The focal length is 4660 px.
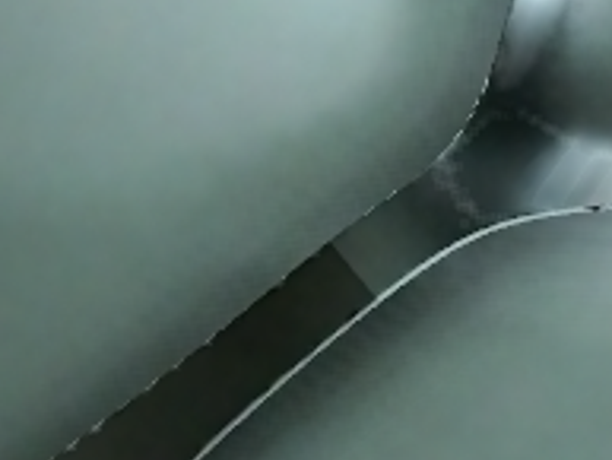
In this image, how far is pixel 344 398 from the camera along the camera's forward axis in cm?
35.2

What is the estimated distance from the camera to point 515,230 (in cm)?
35.6

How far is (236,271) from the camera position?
0.355 metres

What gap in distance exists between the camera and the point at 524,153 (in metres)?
0.352

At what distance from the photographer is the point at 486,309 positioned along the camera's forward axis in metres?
0.354

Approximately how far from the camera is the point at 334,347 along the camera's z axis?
35.4 cm

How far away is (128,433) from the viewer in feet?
1.131

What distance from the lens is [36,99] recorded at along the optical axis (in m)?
0.359

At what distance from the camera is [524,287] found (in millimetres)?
355
